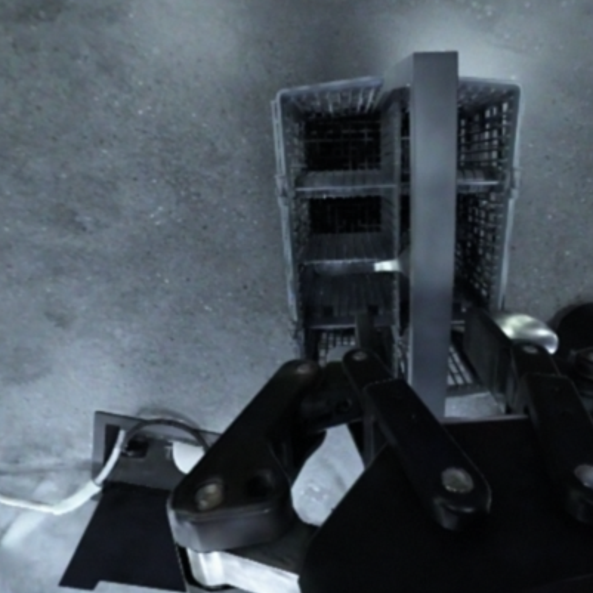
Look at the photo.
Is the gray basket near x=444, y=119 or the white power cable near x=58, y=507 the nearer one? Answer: gray basket
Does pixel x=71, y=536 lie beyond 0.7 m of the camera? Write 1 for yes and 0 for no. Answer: 0
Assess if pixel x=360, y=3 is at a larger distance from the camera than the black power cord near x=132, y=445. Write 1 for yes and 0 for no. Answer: 0
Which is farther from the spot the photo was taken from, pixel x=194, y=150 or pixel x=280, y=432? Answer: pixel x=194, y=150
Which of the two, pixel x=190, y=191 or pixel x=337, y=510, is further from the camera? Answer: pixel x=190, y=191
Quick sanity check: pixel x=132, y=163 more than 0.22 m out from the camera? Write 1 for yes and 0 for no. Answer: 1
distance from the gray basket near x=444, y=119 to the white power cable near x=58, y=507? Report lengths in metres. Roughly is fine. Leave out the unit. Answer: 0.57
